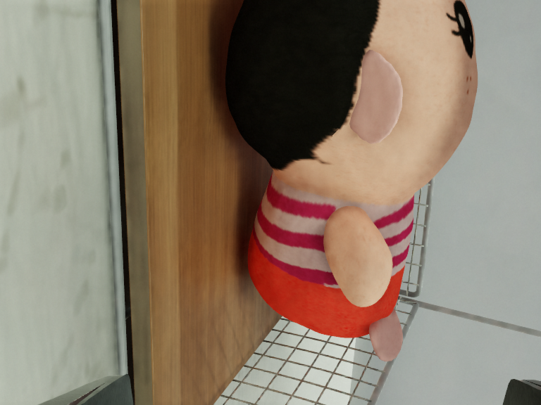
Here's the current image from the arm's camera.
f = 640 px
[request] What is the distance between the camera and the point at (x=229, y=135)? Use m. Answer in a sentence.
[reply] Seen from the camera, the point at (x=229, y=135) lies at a depth of 0.263 meters.
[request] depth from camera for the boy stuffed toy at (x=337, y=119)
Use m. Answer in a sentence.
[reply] The camera sees the boy stuffed toy at (x=337, y=119) at a depth of 0.215 meters.
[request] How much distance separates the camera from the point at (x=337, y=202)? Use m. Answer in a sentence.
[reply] The point at (x=337, y=202) appears at a camera distance of 0.253 meters.
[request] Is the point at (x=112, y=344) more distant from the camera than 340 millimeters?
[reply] No.
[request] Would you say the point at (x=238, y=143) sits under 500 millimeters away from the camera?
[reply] Yes.
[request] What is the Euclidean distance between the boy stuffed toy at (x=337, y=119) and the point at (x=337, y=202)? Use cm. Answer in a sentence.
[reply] The distance separating the boy stuffed toy at (x=337, y=119) and the point at (x=337, y=202) is roughly 4.7 centimeters.
